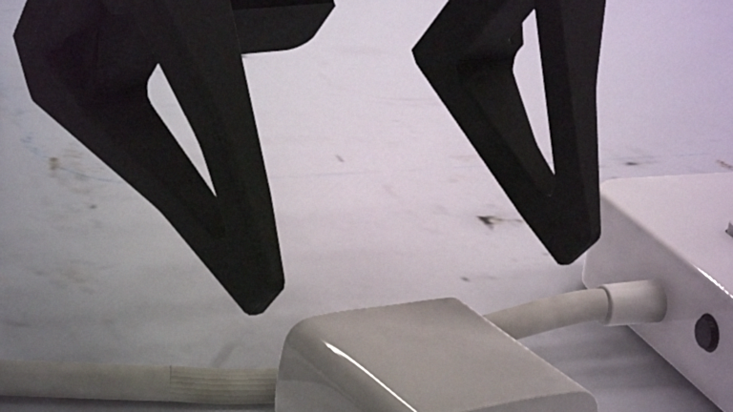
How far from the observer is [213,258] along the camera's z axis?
345 millimetres

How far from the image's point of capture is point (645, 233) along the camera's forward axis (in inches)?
16.91

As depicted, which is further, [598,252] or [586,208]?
[598,252]

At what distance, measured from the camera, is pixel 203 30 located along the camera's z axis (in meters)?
0.329

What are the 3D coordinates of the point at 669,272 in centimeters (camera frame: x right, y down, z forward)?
(7.3, 1.6, 42.0)

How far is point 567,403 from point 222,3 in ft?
0.341

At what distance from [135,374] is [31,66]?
7.0 centimetres

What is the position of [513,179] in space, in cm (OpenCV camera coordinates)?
(3.3, -0.6, 39.5)

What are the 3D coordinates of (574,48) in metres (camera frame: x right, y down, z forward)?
(0.045, -0.034, 0.376)

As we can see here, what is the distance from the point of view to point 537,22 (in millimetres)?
382

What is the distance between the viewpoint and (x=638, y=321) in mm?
422

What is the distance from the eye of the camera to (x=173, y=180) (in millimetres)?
352

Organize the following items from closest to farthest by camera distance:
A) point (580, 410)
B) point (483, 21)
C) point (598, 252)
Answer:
1. point (580, 410)
2. point (483, 21)
3. point (598, 252)

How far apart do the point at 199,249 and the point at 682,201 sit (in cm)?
15.2

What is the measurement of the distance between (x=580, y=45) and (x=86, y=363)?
0.127 meters

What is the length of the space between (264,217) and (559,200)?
0.258 ft

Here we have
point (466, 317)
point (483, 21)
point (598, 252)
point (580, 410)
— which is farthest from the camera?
point (598, 252)

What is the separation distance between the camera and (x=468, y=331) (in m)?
0.368

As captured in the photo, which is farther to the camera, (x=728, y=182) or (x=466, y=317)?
(x=728, y=182)

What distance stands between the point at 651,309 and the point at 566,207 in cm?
5.5

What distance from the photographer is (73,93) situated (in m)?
0.362

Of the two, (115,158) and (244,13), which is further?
(244,13)

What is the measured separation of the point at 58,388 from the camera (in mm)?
377
